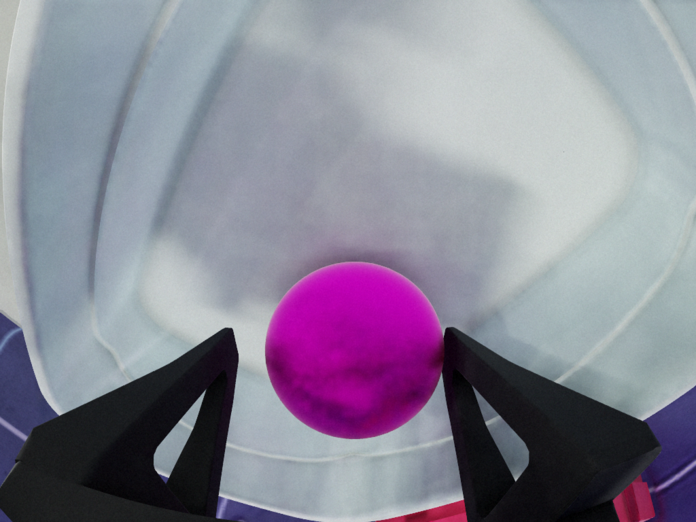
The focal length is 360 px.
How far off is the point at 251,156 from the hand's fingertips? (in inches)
approximately 2.7 inches
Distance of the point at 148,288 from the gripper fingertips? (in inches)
approximately 3.7 inches
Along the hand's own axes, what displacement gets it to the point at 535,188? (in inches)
right 2.6 inches, up 2.0 inches, forward 0.4 inches
